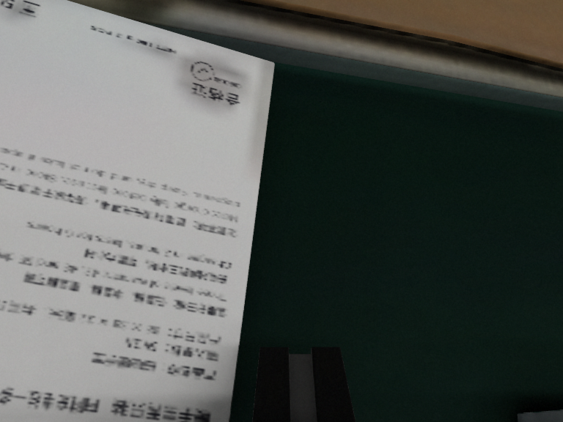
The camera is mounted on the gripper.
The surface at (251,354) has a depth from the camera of 18 cm.
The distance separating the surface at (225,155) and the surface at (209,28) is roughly 8 cm.
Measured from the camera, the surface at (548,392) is 21 cm away.
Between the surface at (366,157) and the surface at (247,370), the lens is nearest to the surface at (247,370).
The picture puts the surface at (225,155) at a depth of 16 cm.
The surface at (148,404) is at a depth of 13 cm.
